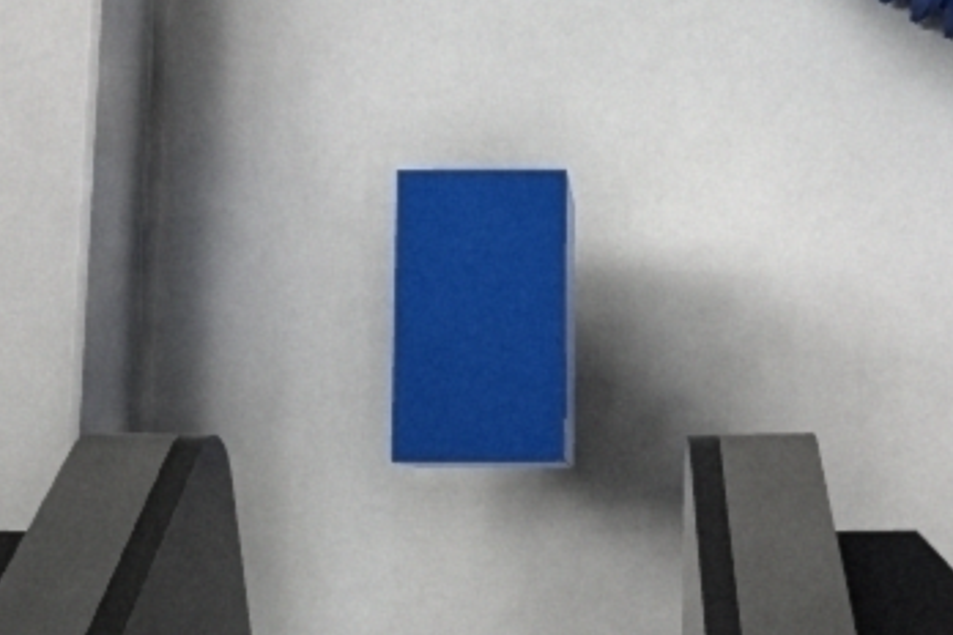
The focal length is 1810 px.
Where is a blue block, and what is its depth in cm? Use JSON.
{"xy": [450, 313], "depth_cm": 12.9}
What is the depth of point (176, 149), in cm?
15.7
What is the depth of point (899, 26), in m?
0.16
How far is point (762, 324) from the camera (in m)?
0.15
